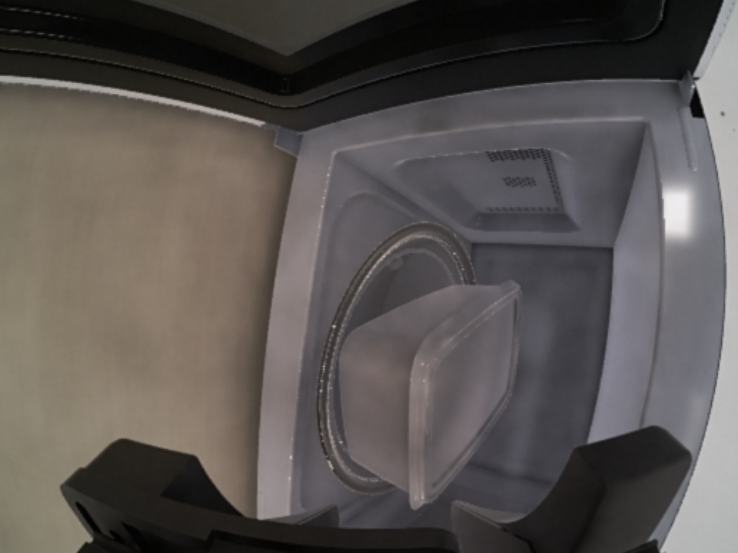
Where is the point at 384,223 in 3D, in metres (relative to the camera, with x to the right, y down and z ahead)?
(0.011, -0.040, 0.258)

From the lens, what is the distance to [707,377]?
0.247 feet

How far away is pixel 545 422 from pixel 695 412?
0.28m

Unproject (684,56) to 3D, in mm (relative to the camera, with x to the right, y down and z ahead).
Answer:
(115, -81, 66)

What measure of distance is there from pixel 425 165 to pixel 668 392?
0.667ft

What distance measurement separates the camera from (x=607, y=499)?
1.24 inches

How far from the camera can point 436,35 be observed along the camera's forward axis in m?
0.10

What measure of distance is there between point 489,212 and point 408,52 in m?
0.23

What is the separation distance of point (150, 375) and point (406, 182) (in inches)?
8.40

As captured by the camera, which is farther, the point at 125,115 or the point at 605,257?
the point at 605,257

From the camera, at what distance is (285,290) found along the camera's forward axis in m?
0.21

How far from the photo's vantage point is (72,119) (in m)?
0.11

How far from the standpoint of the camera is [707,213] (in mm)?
81

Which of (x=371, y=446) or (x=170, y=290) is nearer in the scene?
(x=170, y=290)

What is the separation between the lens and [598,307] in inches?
12.05

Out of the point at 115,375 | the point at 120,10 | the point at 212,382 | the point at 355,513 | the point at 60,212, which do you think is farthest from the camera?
the point at 355,513

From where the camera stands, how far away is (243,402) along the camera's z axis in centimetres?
22.0

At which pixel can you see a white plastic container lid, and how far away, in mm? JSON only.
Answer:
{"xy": [462, 350], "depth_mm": 207}
